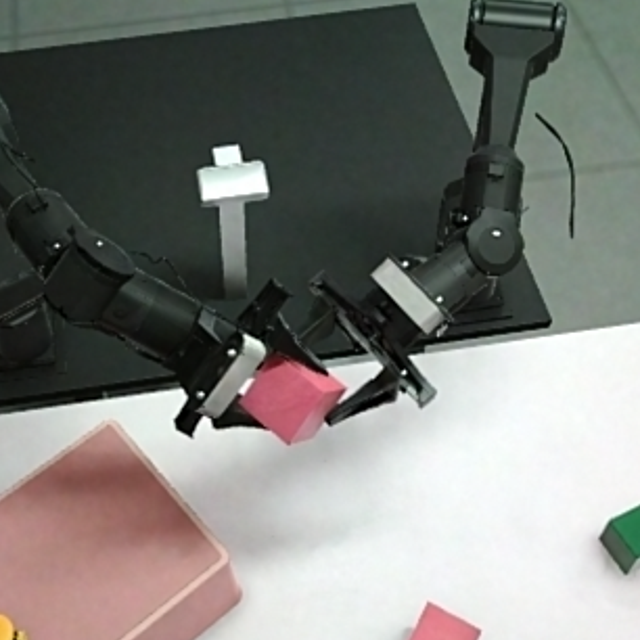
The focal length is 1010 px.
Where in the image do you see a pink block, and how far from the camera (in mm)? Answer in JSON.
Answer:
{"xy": [436, 636], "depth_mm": 1058}

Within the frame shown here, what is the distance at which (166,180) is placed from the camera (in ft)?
4.906

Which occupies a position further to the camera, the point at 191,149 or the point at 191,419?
the point at 191,149

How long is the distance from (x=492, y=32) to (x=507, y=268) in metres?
0.249

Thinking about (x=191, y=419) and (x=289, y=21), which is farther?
(x=289, y=21)

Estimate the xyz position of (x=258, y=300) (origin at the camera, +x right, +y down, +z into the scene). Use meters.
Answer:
(-0.055, -0.018, 0.895)

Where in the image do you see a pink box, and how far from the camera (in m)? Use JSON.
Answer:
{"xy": [130, 559], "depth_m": 1.043}

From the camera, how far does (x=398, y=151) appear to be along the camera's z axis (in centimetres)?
154.4

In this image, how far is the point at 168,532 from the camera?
3.484ft

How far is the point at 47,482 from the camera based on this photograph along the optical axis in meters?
1.088

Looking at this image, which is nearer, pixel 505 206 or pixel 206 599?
pixel 505 206

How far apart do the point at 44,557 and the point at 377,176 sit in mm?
753

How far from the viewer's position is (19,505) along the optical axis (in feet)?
3.514

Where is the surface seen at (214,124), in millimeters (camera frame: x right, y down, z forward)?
(-166, -308, 1569)

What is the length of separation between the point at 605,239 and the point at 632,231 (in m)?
0.073

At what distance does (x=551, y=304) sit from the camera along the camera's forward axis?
2.318 m

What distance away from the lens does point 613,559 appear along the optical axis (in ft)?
3.853

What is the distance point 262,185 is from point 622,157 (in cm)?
168.4

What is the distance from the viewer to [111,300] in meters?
0.821
